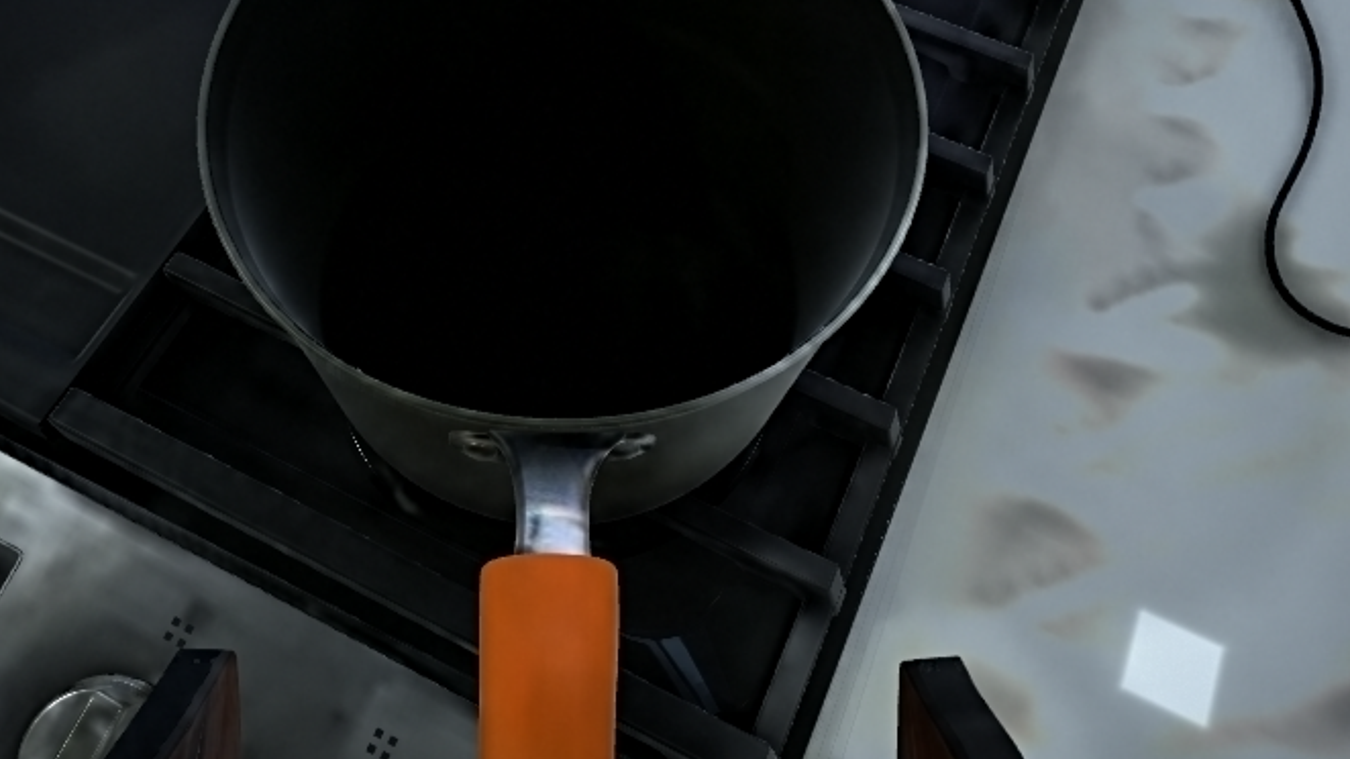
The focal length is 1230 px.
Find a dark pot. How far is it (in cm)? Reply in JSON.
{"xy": [514, 190], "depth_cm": 45.7}
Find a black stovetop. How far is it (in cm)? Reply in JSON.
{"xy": [955, 49], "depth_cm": 50.8}
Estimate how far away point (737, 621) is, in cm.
42.5
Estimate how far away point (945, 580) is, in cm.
42.1
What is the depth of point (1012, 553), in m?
0.43
